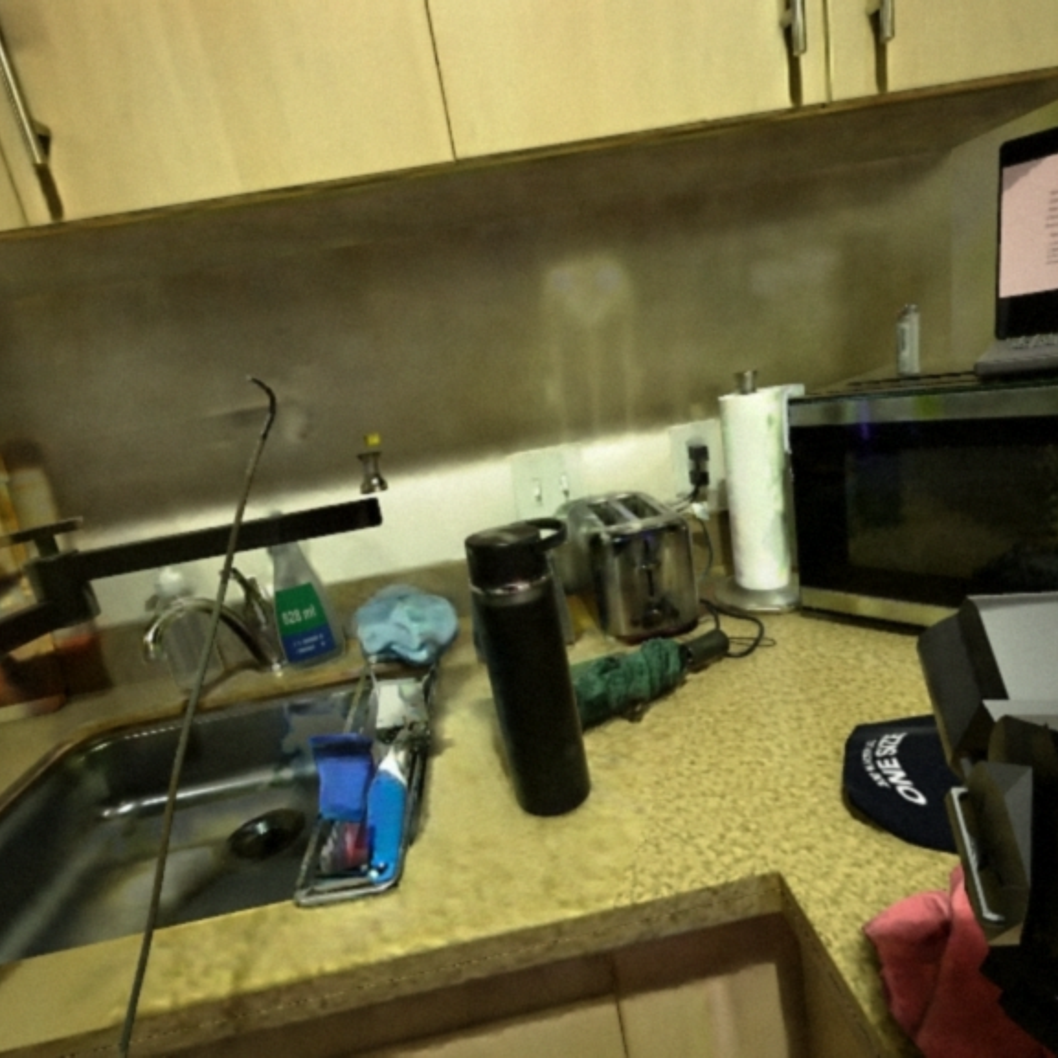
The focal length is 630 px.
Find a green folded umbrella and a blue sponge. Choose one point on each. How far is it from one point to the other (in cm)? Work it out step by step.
Green folded umbrella: at (634, 687), depth ≈ 68.5 cm
Blue sponge: at (342, 755), depth ≈ 66.8 cm
Gap across the image ≈ 32.2 cm
Depth gap = 68.5 - 66.8 = 1.7 cm
Distance = √(gap across the image² + depth gap²) = √(32.2² + 1.7²) = 32.2 cm
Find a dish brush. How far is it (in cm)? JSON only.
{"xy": [381, 829], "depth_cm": 53.5}
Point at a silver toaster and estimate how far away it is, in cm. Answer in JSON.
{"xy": [616, 568], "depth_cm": 81.8}
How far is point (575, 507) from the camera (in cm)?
98.0
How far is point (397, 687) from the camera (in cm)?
83.9
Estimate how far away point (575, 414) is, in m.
1.020
